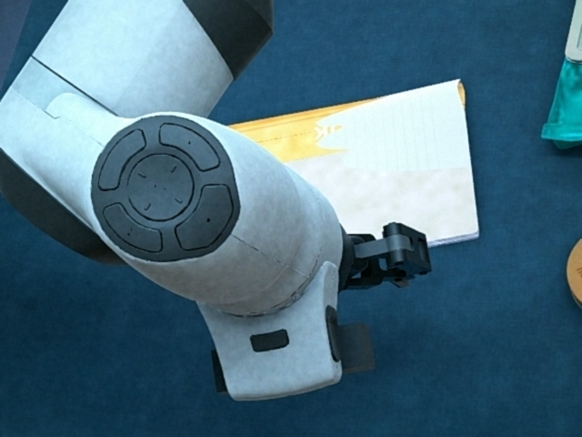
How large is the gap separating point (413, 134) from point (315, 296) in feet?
1.197

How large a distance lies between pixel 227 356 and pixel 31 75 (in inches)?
7.47

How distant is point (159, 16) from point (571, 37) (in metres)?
0.449

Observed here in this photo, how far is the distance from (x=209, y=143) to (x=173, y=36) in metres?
0.082

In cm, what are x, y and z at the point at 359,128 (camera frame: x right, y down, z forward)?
(5.5, -7.2, 111.2)

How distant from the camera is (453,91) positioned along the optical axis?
43.47 inches

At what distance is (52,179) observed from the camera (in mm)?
687

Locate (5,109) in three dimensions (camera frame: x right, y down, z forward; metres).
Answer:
(-0.148, -0.056, 0.714)

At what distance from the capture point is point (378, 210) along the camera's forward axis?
1.063 meters

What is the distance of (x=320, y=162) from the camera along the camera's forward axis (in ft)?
3.627

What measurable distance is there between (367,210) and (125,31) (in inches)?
16.08

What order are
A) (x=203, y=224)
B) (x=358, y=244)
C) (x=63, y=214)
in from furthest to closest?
(x=358, y=244)
(x=63, y=214)
(x=203, y=224)

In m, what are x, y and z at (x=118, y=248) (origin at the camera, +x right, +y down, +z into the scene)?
(-0.081, 0.014, 0.644)

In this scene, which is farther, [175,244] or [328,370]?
[328,370]

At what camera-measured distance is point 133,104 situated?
27.44 inches

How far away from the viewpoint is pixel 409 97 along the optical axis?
3.658 feet

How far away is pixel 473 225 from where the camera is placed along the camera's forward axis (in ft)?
3.381

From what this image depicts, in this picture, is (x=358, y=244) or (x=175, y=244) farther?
(x=358, y=244)

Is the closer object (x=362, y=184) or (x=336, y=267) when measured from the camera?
(x=336, y=267)

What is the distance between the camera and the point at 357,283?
873mm

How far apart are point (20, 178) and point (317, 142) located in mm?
447

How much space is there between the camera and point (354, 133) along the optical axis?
1.112m

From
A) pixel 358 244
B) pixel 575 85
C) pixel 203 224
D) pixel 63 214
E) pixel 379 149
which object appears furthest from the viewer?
pixel 379 149
